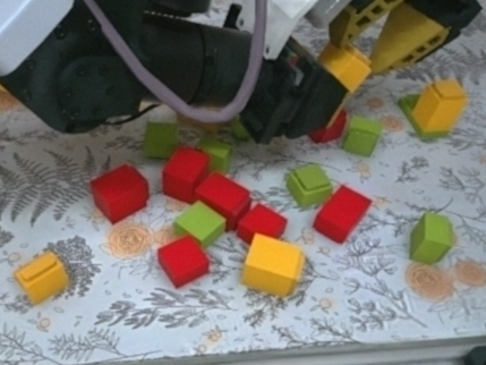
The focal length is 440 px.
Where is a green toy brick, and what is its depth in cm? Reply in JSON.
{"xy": [161, 138], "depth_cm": 43.7}
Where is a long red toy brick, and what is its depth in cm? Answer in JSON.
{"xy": [335, 223], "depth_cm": 38.0}
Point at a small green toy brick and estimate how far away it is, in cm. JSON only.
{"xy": [433, 240], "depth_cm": 36.3}
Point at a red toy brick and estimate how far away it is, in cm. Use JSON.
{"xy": [227, 191], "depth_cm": 38.8}
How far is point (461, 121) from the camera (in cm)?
51.0
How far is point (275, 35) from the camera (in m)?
0.304
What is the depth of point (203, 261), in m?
0.352
